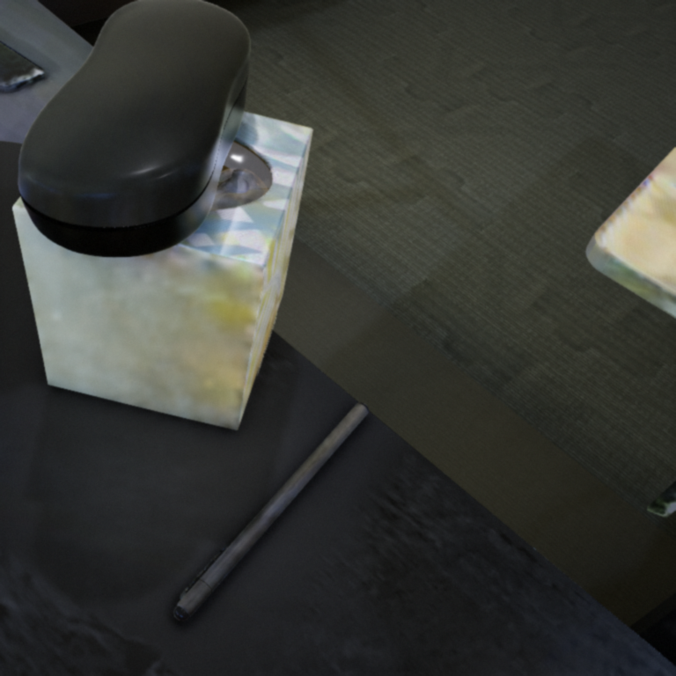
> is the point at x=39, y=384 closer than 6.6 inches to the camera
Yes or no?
no
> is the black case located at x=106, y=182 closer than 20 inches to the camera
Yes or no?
yes
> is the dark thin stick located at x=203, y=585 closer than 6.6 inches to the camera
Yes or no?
no
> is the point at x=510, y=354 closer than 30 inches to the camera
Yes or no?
no
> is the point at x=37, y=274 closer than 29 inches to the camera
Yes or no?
yes
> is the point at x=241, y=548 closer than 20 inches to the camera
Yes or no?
yes
